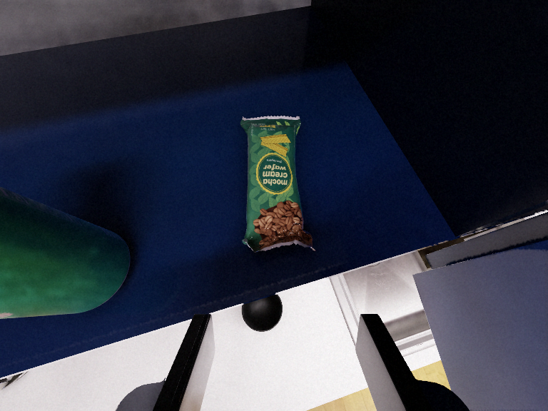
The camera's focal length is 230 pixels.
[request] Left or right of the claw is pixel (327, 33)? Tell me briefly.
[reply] right
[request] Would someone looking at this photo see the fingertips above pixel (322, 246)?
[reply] No.
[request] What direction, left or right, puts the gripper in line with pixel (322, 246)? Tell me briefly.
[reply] Right, that's it.
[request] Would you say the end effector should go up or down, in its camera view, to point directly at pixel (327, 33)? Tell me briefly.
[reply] Up in the wrist-cam view.
